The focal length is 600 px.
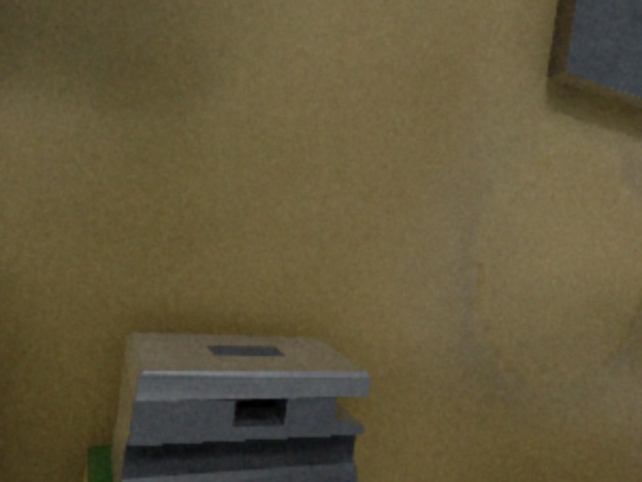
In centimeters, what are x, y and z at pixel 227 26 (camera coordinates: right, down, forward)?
(-2.4, -5.7, 16.4)

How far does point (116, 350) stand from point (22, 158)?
0.05 m

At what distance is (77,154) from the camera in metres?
0.15

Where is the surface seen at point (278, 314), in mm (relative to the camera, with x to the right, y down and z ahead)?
(-11, 21, 175)

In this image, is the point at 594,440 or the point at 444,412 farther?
the point at 594,440

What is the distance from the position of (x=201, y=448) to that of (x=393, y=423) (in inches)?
3.04

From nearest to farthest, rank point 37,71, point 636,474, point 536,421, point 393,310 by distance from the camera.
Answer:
point 37,71 → point 393,310 → point 536,421 → point 636,474

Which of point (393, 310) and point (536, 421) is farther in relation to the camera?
point (536, 421)

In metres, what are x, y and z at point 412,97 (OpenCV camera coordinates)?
(0.029, -0.045, 0.184)

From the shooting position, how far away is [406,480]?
194 mm

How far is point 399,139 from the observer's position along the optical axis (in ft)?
0.60

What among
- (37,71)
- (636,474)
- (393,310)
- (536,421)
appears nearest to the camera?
(37,71)

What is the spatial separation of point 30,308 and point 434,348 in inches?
4.48

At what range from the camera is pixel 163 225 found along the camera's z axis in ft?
0.53

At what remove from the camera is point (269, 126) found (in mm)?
170

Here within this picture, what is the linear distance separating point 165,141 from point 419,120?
2.97 inches

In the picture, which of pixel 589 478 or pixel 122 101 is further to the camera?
pixel 589 478

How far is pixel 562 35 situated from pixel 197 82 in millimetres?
122

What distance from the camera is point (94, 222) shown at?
0.516 ft

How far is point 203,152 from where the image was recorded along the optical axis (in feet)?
0.54

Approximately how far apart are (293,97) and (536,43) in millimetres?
90

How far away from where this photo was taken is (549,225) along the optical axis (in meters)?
0.21

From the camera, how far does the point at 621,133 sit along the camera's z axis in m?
0.21
